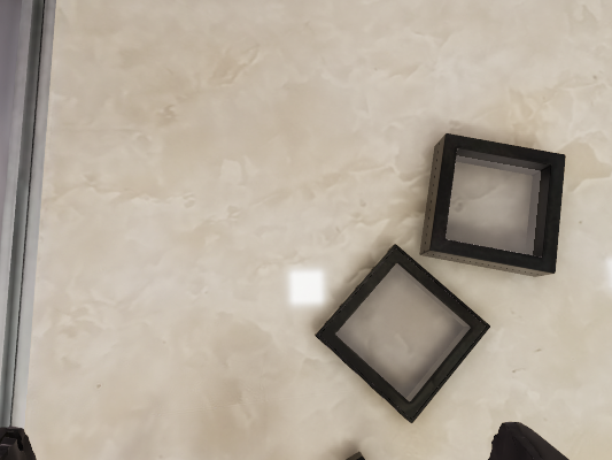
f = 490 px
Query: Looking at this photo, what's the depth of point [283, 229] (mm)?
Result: ~292 mm
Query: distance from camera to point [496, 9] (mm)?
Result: ~326 mm
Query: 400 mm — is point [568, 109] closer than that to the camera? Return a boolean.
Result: true
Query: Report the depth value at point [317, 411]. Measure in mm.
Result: ~274 mm
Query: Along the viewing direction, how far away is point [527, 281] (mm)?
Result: ~294 mm
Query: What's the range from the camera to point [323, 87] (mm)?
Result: ~310 mm
